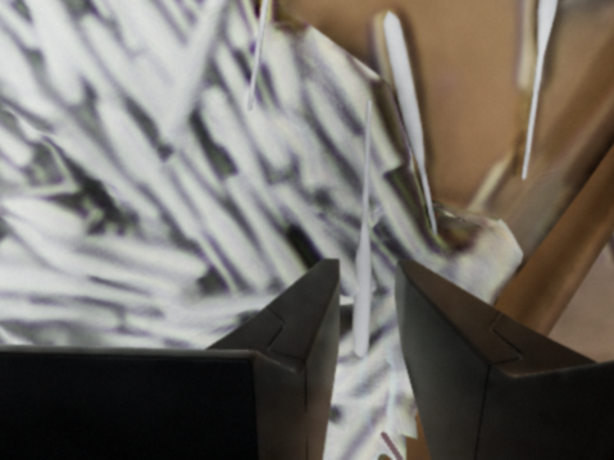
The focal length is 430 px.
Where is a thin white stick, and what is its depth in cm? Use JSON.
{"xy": [364, 294], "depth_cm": 14.6}
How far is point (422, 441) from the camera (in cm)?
16.4
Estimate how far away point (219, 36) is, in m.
0.136
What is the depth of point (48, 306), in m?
0.144
